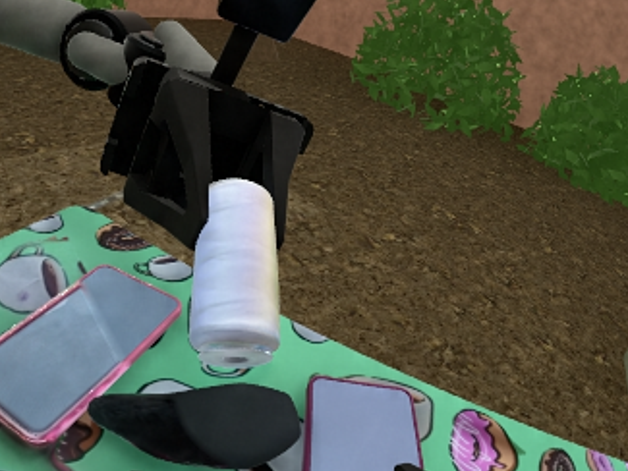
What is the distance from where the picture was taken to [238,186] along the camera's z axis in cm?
16.3

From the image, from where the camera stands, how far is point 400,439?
11.73 inches

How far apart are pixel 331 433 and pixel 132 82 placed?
24.1 cm

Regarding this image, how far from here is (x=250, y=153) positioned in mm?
228

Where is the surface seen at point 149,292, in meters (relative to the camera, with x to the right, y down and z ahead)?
(-0.127, 0.047, 0.353)

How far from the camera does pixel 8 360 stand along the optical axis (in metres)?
0.254

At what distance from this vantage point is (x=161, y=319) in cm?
33.3

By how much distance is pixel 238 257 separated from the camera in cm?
14.7

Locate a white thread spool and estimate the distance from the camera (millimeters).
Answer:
(228,255), 147 millimeters

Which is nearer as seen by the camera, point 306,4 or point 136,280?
point 306,4

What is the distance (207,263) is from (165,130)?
78mm

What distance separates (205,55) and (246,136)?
0.091 metres

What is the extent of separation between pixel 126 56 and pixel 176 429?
237mm

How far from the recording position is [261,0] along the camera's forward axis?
0.673ft

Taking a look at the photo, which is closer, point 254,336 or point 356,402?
point 254,336

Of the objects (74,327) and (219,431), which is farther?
(74,327)

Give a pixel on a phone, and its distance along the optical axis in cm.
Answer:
(29, 381), 24.8 cm

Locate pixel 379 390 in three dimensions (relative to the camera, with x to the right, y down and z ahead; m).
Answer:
(0.050, 0.113, 0.331)

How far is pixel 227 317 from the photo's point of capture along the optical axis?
0.137 metres
